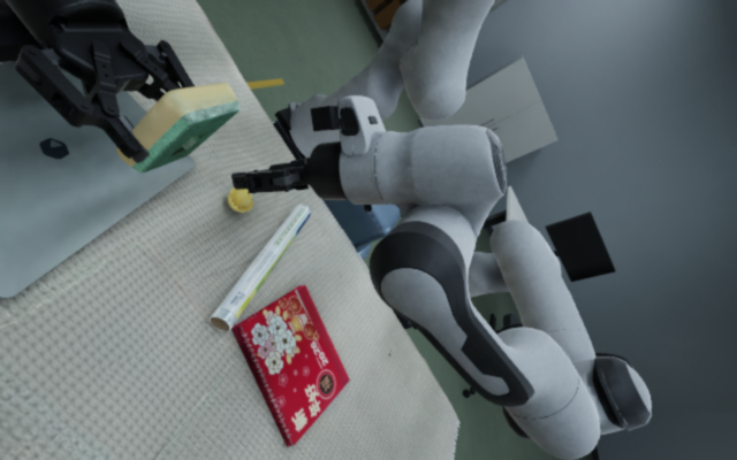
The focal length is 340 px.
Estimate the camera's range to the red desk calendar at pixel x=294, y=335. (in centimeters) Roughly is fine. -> 60 centimetres
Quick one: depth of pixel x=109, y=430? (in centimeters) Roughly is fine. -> 38 centimetres
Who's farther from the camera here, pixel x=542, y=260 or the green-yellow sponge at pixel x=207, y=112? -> Pixel x=542, y=260
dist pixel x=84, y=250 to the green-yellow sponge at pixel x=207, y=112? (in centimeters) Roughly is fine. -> 27 centimetres
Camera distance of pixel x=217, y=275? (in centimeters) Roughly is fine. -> 54 centimetres
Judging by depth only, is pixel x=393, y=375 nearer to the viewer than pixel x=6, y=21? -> No
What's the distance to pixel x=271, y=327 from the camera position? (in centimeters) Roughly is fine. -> 57 centimetres
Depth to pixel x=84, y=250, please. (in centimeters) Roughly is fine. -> 42 centimetres
